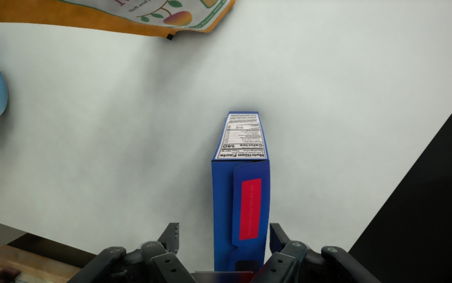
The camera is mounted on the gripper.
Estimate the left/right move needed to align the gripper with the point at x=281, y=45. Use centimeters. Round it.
Right: 6 centimeters.
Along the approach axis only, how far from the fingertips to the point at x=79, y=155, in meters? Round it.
0.15 meters.
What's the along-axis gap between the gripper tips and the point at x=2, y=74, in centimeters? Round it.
11 centimeters.
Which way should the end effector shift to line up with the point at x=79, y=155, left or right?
Left.
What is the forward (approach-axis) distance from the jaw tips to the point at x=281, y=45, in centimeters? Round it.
6 centimeters.
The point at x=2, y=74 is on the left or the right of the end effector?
Left.
